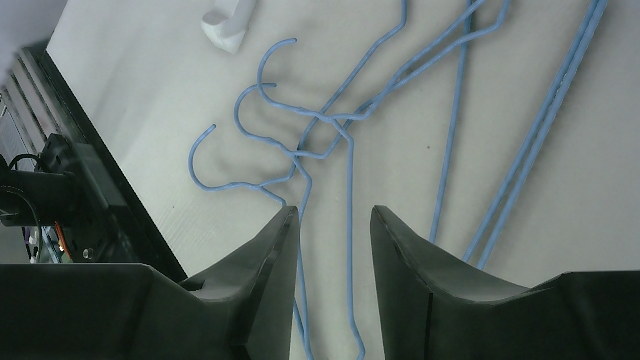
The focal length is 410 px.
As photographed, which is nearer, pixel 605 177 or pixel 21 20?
pixel 605 177

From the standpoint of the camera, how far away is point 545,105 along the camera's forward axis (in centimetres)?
22.3

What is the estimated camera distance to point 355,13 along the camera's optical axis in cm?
31.3

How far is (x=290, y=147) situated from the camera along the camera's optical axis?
335 mm

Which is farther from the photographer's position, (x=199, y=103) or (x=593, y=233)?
(x=199, y=103)

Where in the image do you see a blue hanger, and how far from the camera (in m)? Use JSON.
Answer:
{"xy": [450, 28], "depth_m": 0.262}

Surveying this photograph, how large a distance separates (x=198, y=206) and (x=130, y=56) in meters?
0.212

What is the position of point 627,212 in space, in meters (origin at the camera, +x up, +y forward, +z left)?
(-0.017, 0.213, -0.158)

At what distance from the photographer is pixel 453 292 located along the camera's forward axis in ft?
0.219

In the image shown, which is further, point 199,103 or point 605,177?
point 199,103

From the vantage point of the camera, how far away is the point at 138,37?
467 millimetres

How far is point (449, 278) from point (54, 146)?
581 millimetres

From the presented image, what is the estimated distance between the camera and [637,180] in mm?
212

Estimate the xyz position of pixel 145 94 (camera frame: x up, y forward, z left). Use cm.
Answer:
(9.3, 45.0, 18.9)

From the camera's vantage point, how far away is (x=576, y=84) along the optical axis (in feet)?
0.755

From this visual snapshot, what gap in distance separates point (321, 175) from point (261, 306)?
24.4 centimetres

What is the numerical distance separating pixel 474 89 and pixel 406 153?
2.30 inches

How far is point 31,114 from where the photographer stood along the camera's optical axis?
60.4 cm
